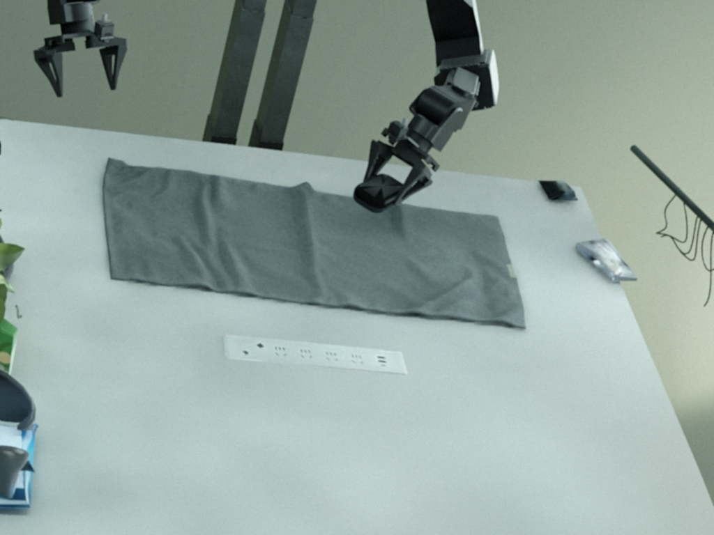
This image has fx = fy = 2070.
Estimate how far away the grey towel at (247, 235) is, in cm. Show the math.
Physical size: about 71.6 cm
Edges: (103, 218), (514, 269)
Apparent size = sqrt((514 - 103)^2 + (269 - 218)^2) = 414 px
Depth = focal length * physical size / apparent size = 2070 * 71.6 / 414 = 358.0 cm
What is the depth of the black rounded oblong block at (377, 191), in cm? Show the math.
Physical size: about 6.6 cm
Edges: (359, 183), (394, 200)
Apparent size = sqrt((394 - 359)^2 + (200 - 183)^2) = 39 px
Depth = focal length * physical size / apparent size = 2070 * 6.6 / 39 = 350.3 cm
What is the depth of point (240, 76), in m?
3.951
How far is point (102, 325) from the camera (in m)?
3.210
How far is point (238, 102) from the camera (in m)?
3.984
